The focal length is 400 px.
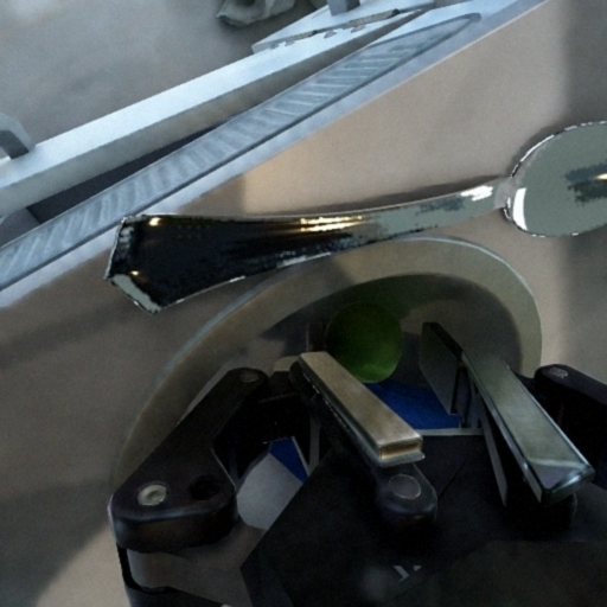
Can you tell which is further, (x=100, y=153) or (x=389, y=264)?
(x=100, y=153)

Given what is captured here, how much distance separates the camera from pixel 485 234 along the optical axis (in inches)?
4.67

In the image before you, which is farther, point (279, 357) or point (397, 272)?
point (279, 357)

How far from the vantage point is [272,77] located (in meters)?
0.16

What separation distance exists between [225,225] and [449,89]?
0.201ft

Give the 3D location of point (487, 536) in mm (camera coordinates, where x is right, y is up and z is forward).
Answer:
(33, -41, 71)

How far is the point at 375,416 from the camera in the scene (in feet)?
0.27

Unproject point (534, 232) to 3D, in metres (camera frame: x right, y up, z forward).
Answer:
(0.069, 0.021, 0.119)

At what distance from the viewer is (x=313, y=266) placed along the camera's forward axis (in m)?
0.10

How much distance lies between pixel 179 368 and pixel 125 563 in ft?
0.13

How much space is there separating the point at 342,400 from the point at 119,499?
4.9cm

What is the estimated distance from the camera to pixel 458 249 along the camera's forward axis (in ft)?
0.38

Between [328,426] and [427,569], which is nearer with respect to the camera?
[427,569]

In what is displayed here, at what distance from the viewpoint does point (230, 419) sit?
0.10m

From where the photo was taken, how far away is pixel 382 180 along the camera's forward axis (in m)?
0.10

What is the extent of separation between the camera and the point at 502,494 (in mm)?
78

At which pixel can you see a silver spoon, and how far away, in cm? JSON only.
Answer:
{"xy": [560, 168], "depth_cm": 11.6}

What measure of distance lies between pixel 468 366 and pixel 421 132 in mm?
66
